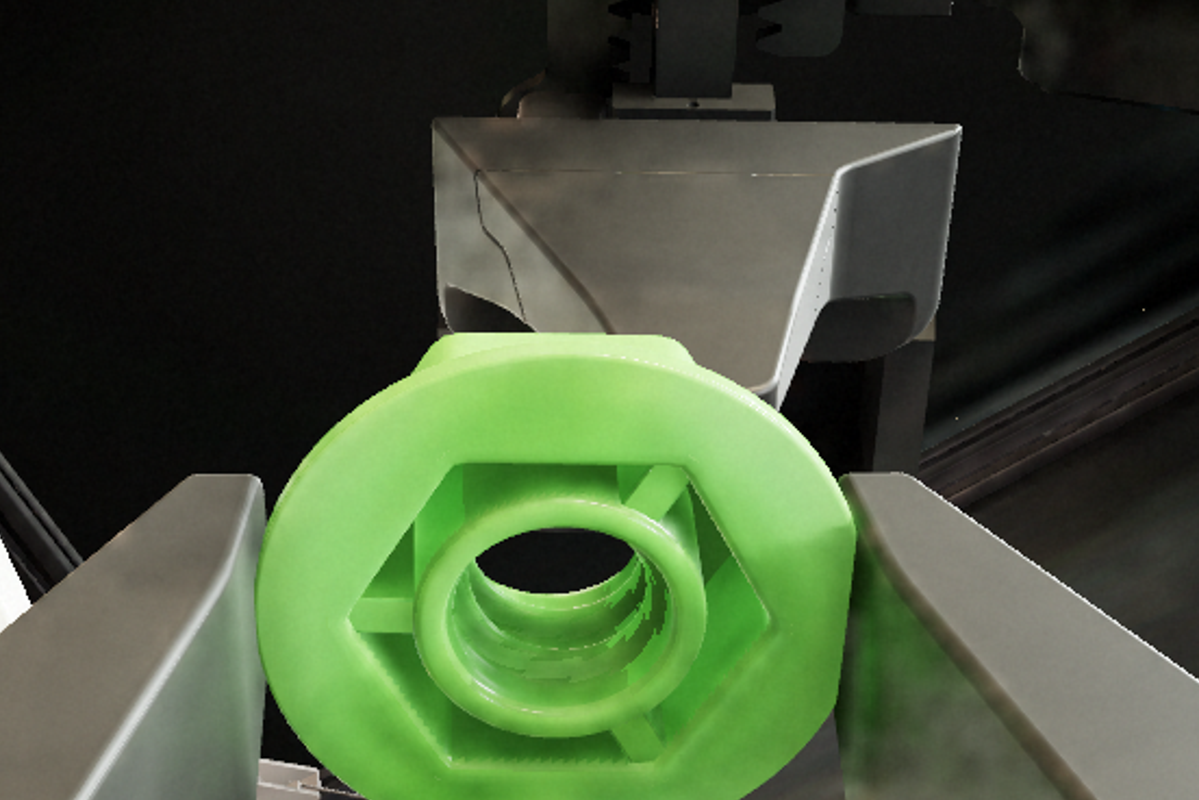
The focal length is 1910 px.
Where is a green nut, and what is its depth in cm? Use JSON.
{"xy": [518, 744], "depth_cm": 11.3}
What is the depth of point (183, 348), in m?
0.703
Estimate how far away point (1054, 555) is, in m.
0.697
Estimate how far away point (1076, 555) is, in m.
0.691
